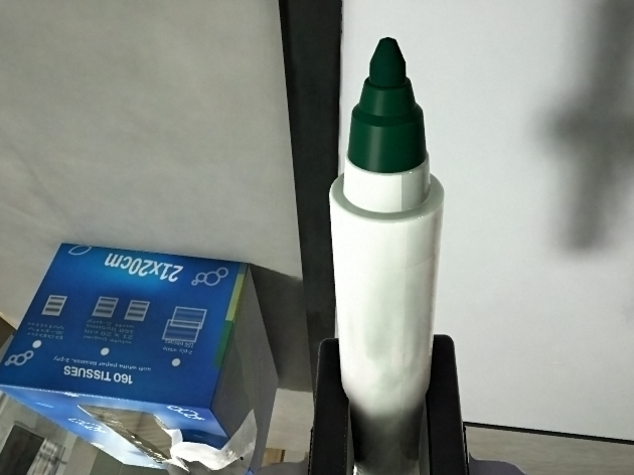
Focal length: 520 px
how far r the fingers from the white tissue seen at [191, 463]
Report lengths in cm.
33.8 cm
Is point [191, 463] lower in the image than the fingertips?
yes
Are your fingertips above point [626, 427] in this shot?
yes
